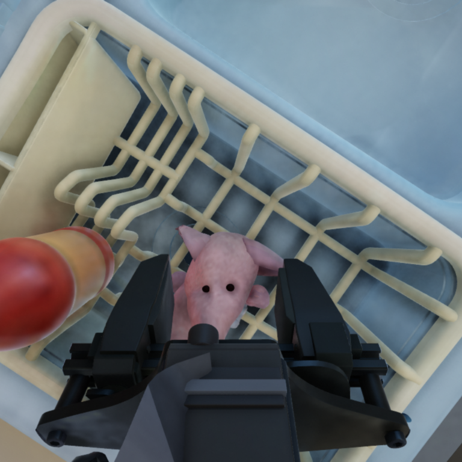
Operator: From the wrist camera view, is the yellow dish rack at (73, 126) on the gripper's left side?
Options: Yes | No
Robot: Yes
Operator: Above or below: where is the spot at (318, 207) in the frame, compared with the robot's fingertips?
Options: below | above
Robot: above
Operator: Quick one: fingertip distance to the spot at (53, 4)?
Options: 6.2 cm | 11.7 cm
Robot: 11.7 cm
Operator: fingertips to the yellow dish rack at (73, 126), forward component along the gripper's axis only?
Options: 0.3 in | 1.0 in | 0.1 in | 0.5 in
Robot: 1.0 in
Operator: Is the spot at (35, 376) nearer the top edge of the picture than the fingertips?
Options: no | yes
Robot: no
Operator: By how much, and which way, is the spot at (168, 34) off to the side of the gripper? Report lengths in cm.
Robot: 2.0 cm left.
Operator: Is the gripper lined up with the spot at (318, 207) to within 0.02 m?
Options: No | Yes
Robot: No
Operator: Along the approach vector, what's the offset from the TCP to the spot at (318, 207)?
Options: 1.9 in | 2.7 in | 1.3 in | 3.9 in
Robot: 1.9 in
